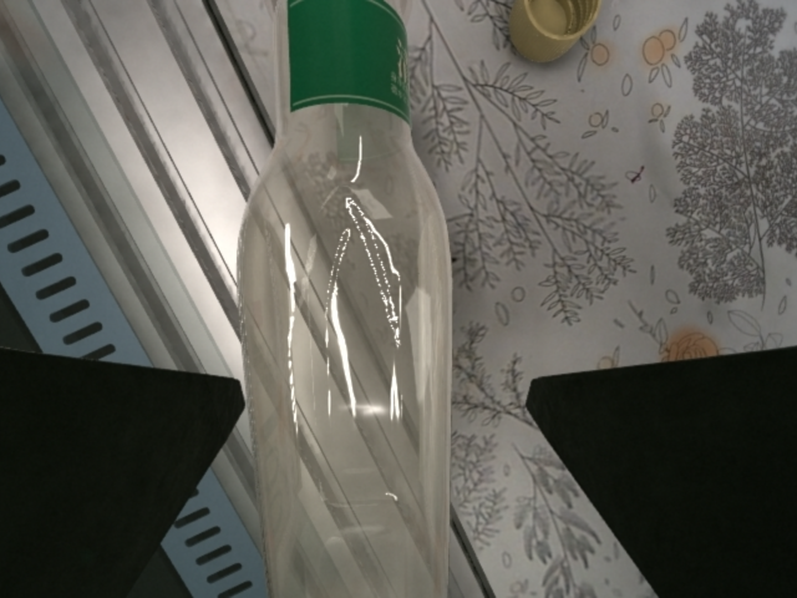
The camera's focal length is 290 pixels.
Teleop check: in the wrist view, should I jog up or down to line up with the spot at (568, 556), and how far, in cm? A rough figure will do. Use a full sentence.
To bring the jaws onto the spot at (568, 556) vertically in the wrist view, the gripper should travel 12 cm down.
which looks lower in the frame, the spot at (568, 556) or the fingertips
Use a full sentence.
The spot at (568, 556) is lower in the frame.
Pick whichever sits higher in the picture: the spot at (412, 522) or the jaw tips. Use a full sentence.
The jaw tips are higher in the picture.
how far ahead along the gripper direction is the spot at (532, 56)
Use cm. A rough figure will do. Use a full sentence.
In the pointing direction, the distance still to close between the jaws and the spot at (532, 56) is 7 cm.
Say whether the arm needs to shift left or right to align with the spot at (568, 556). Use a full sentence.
With respect to the fingers, the spot at (568, 556) is located on the right.
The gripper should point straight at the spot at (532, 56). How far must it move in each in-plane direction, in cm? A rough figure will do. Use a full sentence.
Relative to where the gripper currently aims, the spot at (532, 56) lies 6 cm right and 10 cm up.
